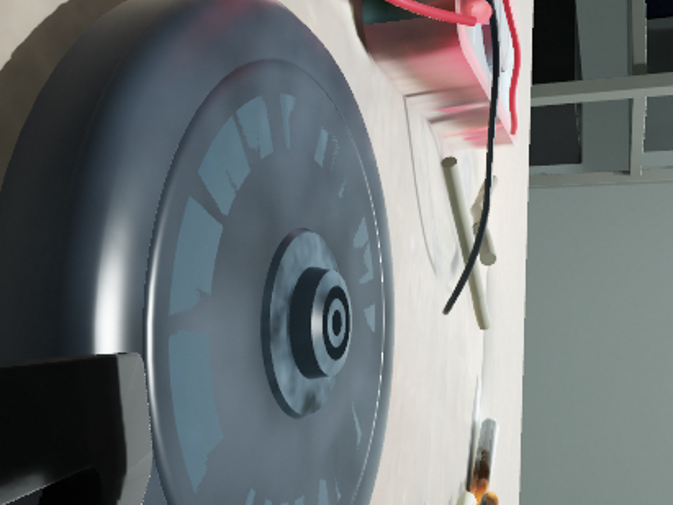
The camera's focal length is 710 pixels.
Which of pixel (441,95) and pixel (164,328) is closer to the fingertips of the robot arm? pixel (164,328)
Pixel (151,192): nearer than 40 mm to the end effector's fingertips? Nope
